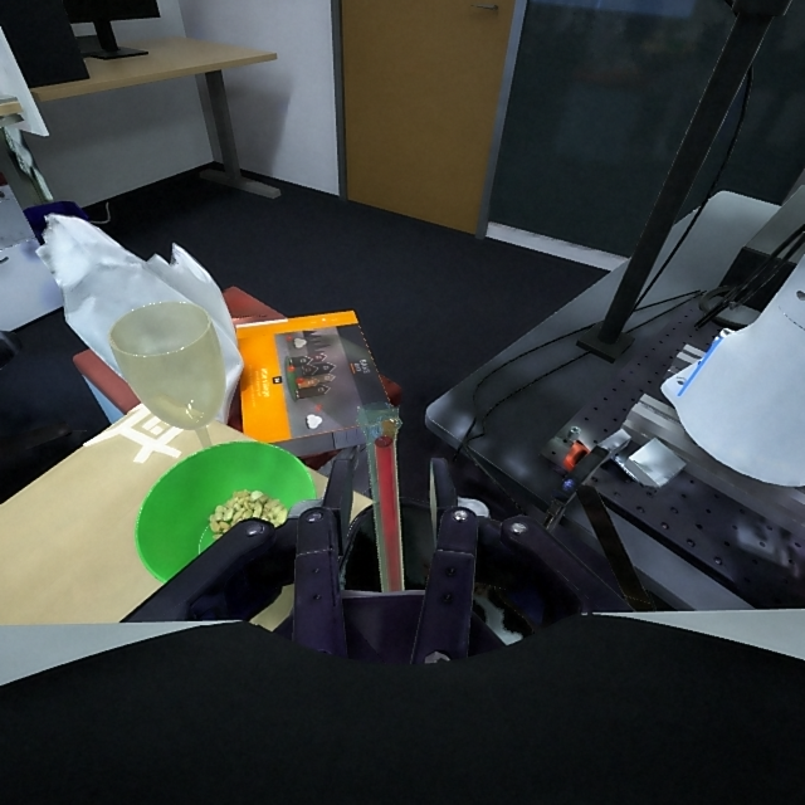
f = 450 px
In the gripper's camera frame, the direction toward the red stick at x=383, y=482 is down.
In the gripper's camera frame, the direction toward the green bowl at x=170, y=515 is down.
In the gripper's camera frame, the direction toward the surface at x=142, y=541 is down.
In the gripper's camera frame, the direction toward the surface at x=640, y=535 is down.
